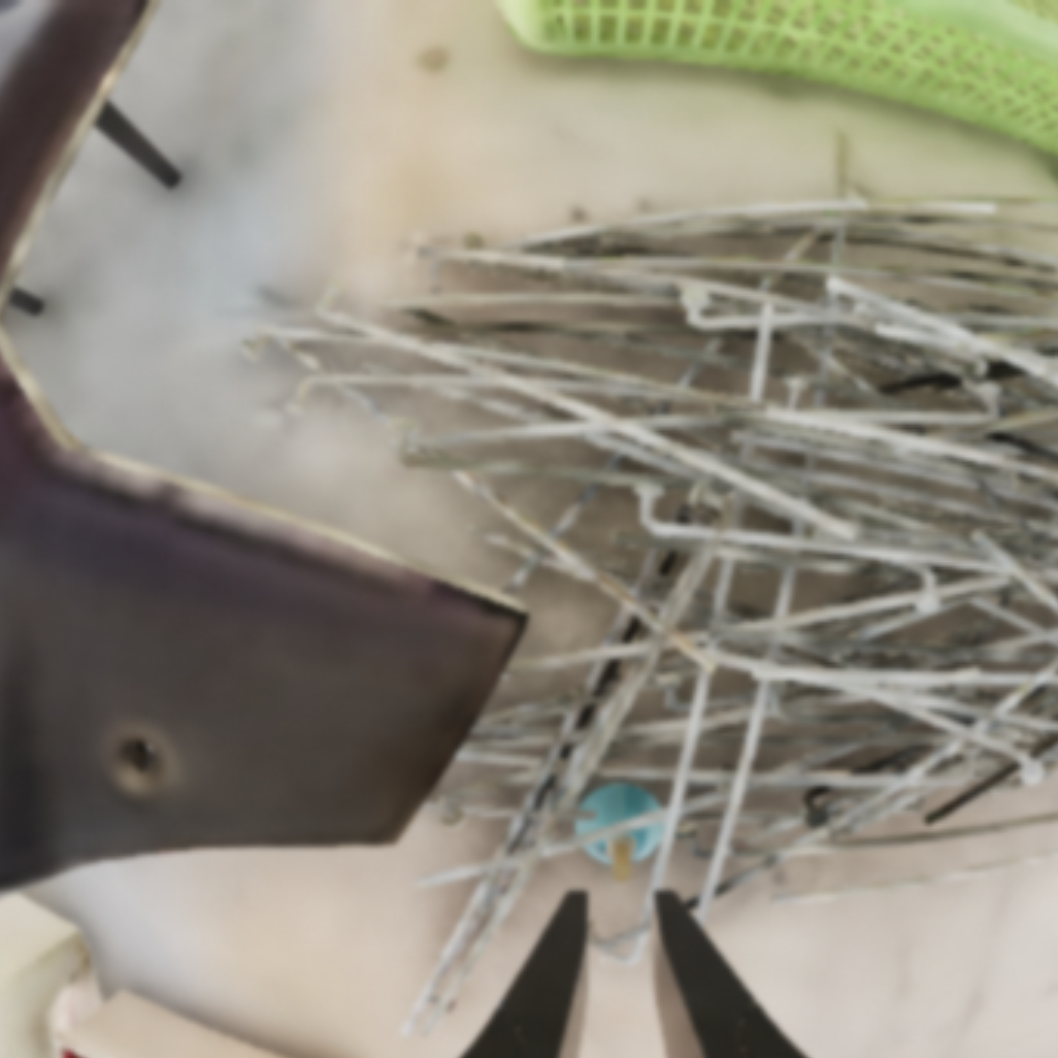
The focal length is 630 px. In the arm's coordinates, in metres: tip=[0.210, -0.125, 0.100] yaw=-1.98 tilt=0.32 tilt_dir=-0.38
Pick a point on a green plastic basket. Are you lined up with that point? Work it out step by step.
Green plastic basket: at (926, 47)
Going straight down, the gripper lands at: (617, 861)
Offset right in the picture ~ 0.101 m
Offset up in the picture ~ 0.235 m
Picture right, in the arm's axes = (cos(yaw), sin(yaw)) = (cos(-1.98), sin(-1.98)) = (-0.398, -0.917)
Picture up, in the arm's axes = (-sin(yaw), cos(yaw)) = (0.917, -0.398)
Move = offset right * picture right + offset up * picture up = 0.101 * (-0.398, -0.917) + 0.235 * (0.917, -0.398) = (0.175, -0.186) m
New position = tip + move = (0.210, -0.125) + (0.175, -0.186) = (0.385, -0.311) m
Distance to move = sqrt(0.175**2 + (-0.186)**2) = 0.255 m
Lined up (within 0.02 m)? 0.255 >= 0.02, so no
